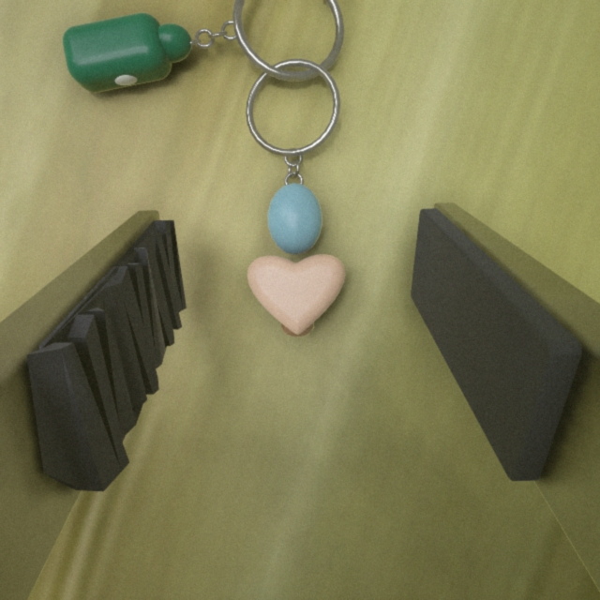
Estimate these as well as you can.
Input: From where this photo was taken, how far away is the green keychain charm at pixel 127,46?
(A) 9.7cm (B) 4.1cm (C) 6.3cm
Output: (A)
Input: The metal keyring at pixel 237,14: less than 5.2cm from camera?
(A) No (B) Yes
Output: (A)
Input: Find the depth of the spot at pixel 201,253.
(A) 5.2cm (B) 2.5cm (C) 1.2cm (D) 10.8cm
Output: (D)
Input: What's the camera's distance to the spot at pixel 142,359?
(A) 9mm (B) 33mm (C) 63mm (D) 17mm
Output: (C)
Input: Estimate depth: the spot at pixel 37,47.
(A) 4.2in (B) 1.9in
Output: (A)
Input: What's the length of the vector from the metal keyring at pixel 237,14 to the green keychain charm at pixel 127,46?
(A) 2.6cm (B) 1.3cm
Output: (A)
